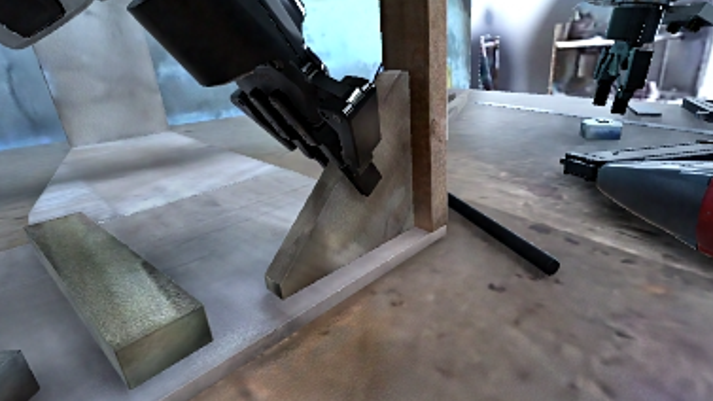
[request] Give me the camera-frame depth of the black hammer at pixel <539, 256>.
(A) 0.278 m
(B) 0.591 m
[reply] (A) 0.278 m
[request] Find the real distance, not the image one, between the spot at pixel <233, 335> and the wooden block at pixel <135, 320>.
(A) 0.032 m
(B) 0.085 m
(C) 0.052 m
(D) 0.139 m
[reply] (C) 0.052 m
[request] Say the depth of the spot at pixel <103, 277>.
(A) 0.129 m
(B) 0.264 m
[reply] (B) 0.264 m
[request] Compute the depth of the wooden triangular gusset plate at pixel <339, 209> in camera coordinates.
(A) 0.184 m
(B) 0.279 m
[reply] (B) 0.279 m
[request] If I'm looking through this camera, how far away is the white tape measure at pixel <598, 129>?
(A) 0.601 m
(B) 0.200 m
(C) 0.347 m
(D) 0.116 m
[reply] (A) 0.601 m
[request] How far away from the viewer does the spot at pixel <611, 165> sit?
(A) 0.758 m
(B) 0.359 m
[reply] (B) 0.359 m
